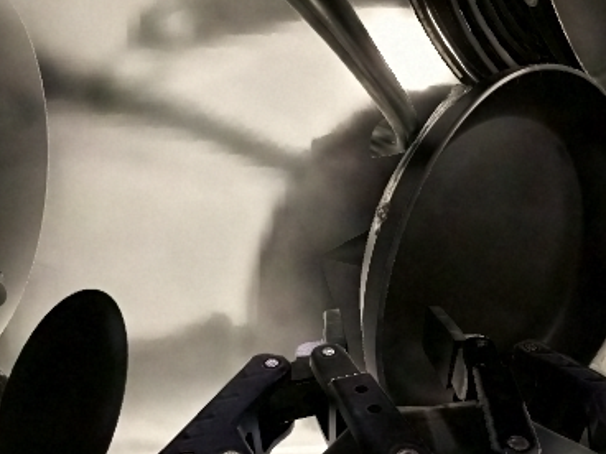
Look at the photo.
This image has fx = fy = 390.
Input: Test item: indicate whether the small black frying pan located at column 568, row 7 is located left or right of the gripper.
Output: right
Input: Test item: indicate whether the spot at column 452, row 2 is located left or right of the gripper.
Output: right
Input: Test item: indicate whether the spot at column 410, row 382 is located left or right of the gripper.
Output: right
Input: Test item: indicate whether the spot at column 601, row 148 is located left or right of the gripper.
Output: right
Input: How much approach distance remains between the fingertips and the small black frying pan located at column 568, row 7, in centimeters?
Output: about 9.5 cm
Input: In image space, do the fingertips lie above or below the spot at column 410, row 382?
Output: above
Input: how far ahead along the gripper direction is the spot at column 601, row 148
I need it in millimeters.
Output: about 88 mm
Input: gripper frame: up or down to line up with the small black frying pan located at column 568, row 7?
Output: up
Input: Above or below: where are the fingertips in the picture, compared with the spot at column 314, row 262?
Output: below
